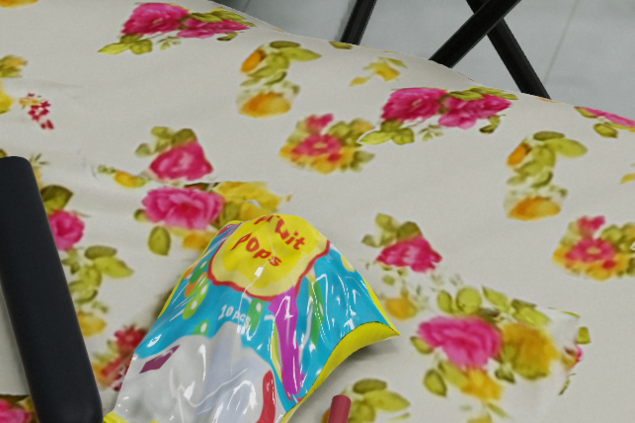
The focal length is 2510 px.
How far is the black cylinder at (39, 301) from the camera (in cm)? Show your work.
Real size ≈ 4.4 cm
Edges: (7, 310), (69, 293)
Size in pixels = sqrt((69 - 7)^2 + (310 - 293)^2) = 64 px
Distance = focal length * real size / size in pixels = 2510 * 4.4 / 64 = 172.6 cm
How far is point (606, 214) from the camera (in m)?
1.77
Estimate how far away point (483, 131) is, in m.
1.81
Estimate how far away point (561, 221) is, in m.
1.76
